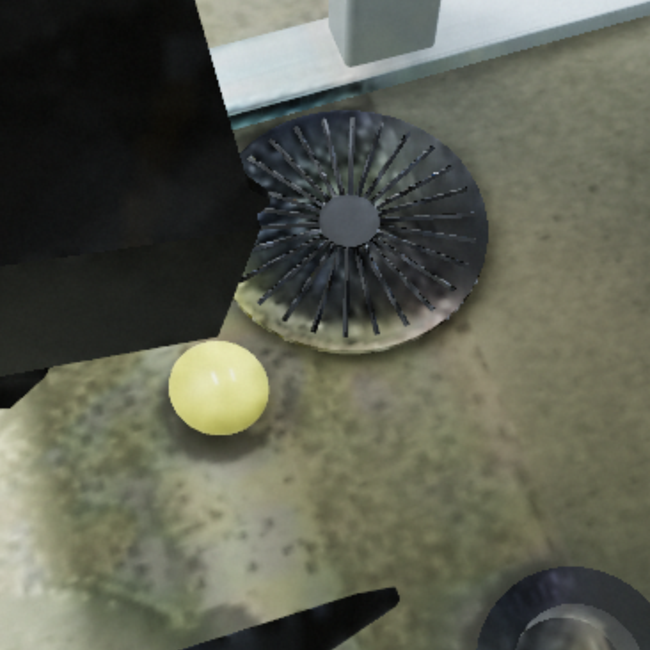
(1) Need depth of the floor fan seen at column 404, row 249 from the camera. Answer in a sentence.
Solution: Looking through the camera, the floor fan seen at column 404, row 249 is about 79.5 cm away.
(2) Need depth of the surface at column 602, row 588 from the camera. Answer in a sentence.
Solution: Looking through the camera, the surface at column 602, row 588 is about 65.8 cm away.
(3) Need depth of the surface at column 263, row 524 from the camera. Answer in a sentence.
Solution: Looking through the camera, the surface at column 263, row 524 is about 71.8 cm away.
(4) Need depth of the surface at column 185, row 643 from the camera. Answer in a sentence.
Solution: Looking through the camera, the surface at column 185, row 643 is about 68.3 cm away.
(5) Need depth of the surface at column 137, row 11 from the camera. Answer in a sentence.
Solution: Looking through the camera, the surface at column 137, row 11 is about 8.8 cm away.
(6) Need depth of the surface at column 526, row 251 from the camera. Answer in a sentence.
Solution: Looking through the camera, the surface at column 526, row 251 is about 81.6 cm away.
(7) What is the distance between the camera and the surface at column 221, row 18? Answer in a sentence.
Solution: The distance from the camera to the surface at column 221, row 18 comes out to 91.8 cm.
